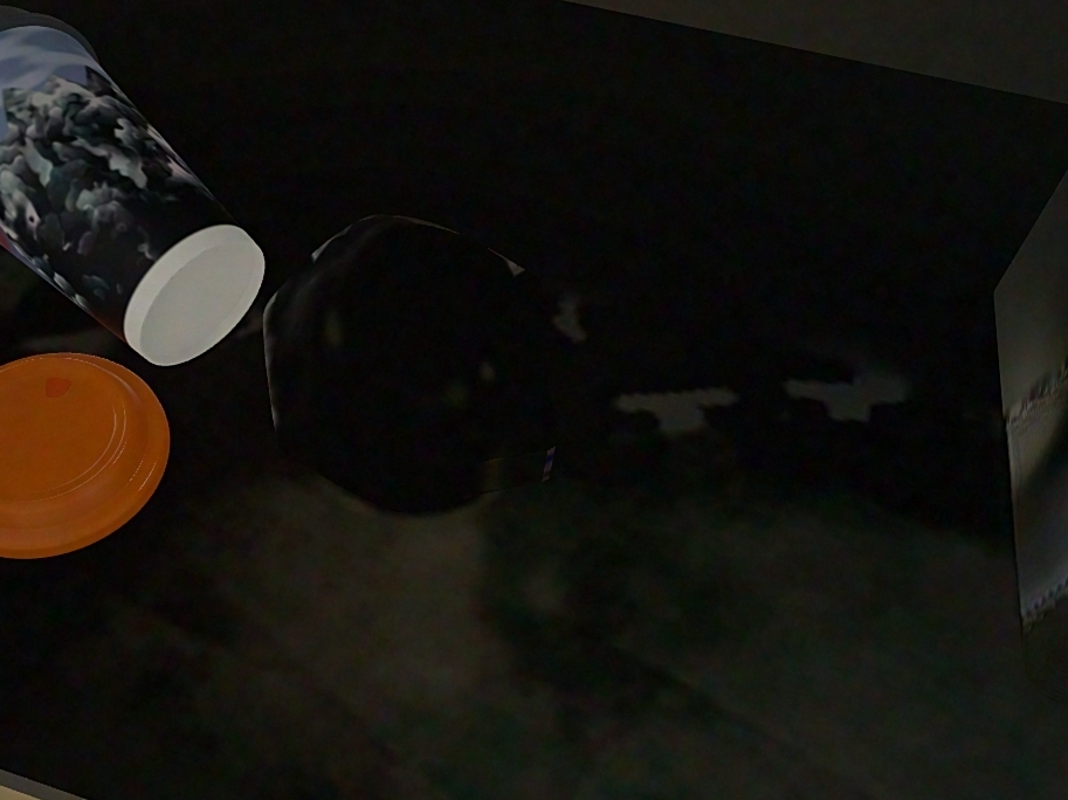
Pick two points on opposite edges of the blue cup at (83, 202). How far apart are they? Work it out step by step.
Actual size: about 7.2 cm
Edge pixels: (19, 259), (160, 135)
Apparent size = sqrt((160 - 19)^2 + (259 - 135)^2) = 188 px
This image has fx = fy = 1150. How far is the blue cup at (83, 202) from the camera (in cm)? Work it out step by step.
Depth = focal length * actual size / apparent size = 1150 * 7.2 / 188 = 44.0 cm
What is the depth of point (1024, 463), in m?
0.418
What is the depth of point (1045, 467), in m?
0.397
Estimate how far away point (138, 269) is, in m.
0.410
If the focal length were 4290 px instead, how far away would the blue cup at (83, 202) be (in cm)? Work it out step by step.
Depth = focal length * actual size / apparent size = 4290 * 7.2 / 188 = 164.3 cm
